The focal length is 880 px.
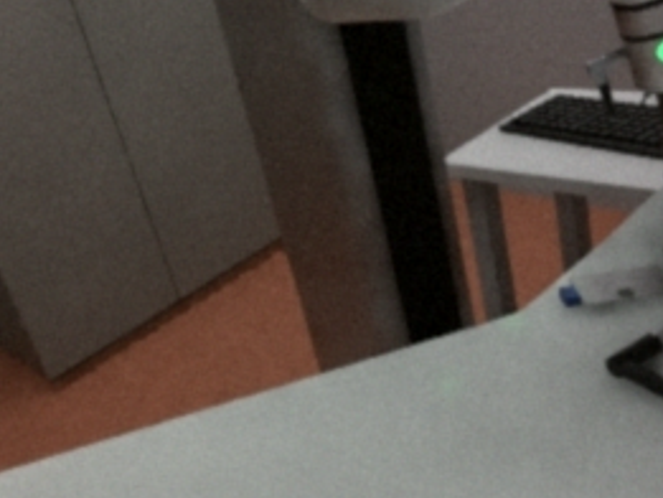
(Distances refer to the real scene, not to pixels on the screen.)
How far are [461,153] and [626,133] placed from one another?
0.795 feet

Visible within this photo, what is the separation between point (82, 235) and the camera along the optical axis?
2266 mm

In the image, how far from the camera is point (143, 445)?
72.2 centimetres

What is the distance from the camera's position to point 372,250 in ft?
3.41

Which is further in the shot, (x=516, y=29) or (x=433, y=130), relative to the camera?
(x=516, y=29)

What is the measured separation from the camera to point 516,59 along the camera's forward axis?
8.192ft

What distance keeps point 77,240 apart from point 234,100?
0.62m

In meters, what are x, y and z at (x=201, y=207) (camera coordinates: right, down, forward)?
(-0.372, -0.121, 2.515)

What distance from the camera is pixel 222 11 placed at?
1.00 m

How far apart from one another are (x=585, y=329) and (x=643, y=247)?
0.436ft

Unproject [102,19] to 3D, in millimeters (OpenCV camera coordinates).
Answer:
(-577, -582, 2203)

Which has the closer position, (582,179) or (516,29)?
(582,179)

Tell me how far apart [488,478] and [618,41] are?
1.86 metres

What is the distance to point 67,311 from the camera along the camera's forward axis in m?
2.27

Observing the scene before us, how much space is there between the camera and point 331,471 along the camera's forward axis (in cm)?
64.5

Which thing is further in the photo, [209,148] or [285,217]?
[209,148]

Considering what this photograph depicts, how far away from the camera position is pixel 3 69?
80.56 inches
